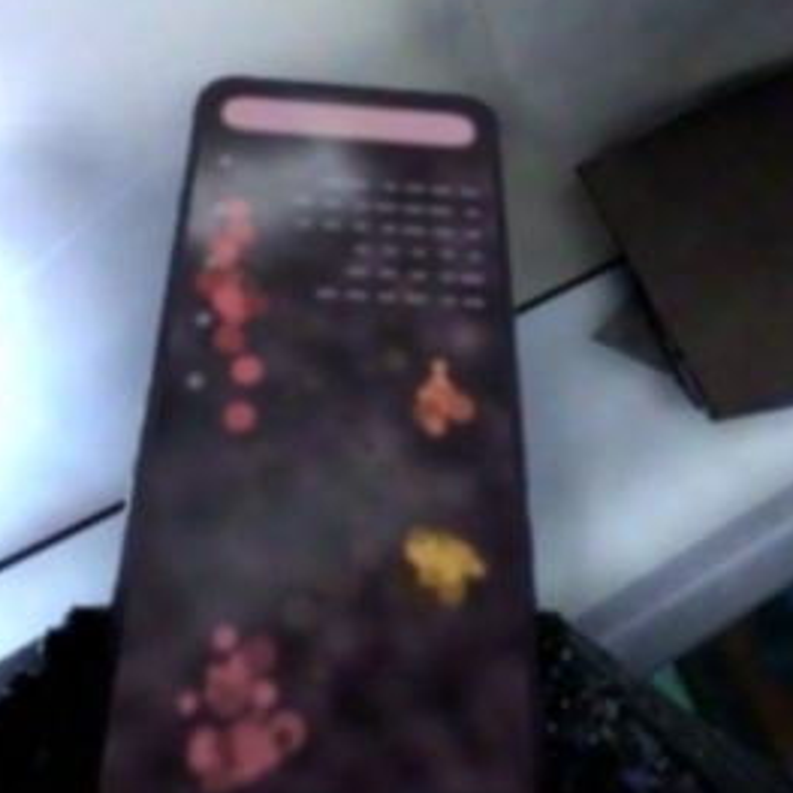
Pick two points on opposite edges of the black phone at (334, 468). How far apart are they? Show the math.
Physical size ≈ 7.5 cm
Edge pixels: (133, 468), (527, 468)
Size in the image = 527 - 133 = 394 px
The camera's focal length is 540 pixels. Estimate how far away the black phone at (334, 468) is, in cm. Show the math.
Distance from the camera = focal length × physical size / size in the image = 540 × 7.5 / 394 = 10.3 cm
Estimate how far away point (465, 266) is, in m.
0.119
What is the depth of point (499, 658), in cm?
9.3
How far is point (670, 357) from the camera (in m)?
0.147
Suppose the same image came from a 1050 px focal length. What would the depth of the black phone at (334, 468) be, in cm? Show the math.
Distance from the camera = focal length × physical size / size in the image = 1050 × 7.5 / 394 = 20.0 cm
